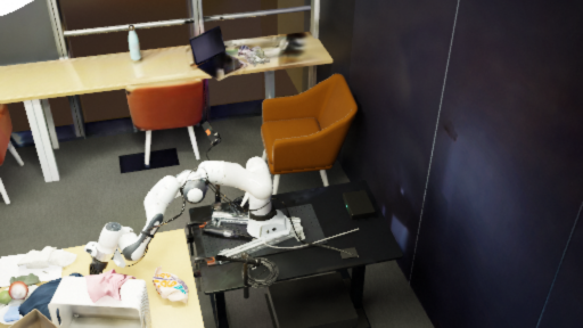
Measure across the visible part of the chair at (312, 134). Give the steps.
Physical size ≈ 63.4 cm
Edges: (264, 148), (352, 123)
Size in pixels = √((352 - 264)² + (148 - 123)²) = 91 px
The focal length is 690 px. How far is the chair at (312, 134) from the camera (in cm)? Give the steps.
Distance = focal length × physical size / size in pixels = 690 × 63.4 / 91 = 480.7 cm
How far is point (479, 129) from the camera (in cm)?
313.0
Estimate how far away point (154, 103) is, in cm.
469.7
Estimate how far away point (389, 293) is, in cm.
422.0
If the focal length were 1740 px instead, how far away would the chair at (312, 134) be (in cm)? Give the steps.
Distance = focal length × physical size / size in pixels = 1740 × 63.4 / 91 = 1212.3 cm
